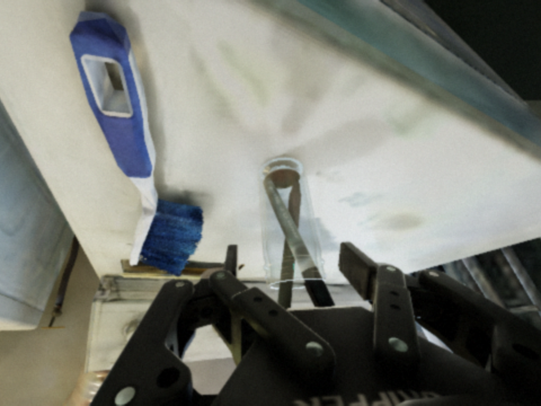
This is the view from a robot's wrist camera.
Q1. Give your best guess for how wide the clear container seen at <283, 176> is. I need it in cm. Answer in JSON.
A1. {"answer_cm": 4.1}

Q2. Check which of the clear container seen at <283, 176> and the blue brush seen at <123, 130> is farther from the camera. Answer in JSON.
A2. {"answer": "clear container"}

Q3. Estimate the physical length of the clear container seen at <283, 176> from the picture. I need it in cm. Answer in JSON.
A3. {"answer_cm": 10.8}

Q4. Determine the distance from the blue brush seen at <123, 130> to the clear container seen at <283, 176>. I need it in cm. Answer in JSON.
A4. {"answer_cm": 11.3}

